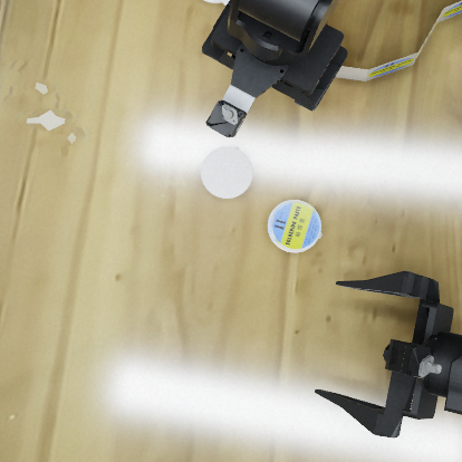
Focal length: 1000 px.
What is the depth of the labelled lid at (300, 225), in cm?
101.9
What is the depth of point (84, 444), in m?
1.051
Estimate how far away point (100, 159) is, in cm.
108.6
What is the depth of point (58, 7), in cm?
111.7
